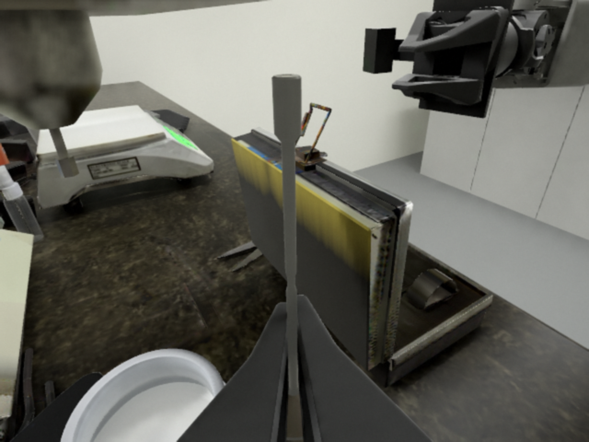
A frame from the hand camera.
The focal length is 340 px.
Between the short silver cylinder at (417, 288) and the digital scale at (181, 157), what's closest to the camera? Answer: short silver cylinder
How far back from the lens is the clear spray bottle at (25, 213)? I need it in millimetres. Just the number. Answer: 475
Which is at less depth: point (382, 387) or point (57, 320)? Answer: point (382, 387)
How far from the camera would you say point (8, 196) is? I need it in millimetres. Just the number. Answer: 457
how far is the digital scale at (181, 157) from the short silver cylinder at (417, 288) in real life
I need it in millimetres. Just the number. Answer: 464
Next: point (234, 366) or point (52, 91), which is closer to the camera? Answer: point (52, 91)
What distance is point (316, 287) from the camera at? I need it in millimetres. Just the number. Answer: 282
